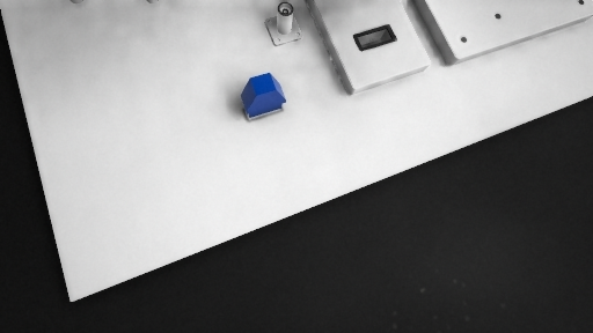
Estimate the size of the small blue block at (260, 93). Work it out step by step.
Physical size ≈ 2.0 cm
Opposite edges: (242, 100), (281, 87)
Size in pixels = sqrt((281 - 242)^2 + (100 - 87)^2) = 41 px
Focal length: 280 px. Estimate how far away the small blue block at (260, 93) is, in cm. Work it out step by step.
Depth = focal length * physical size / size in pixels = 280 * 2.0 / 41 = 13.7 cm
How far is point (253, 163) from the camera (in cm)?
14.6
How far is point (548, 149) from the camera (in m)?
0.172
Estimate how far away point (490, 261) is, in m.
0.154
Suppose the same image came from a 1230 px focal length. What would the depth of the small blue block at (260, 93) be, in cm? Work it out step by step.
Depth = focal length * physical size / size in pixels = 1230 * 2.0 / 41 = 60.0 cm
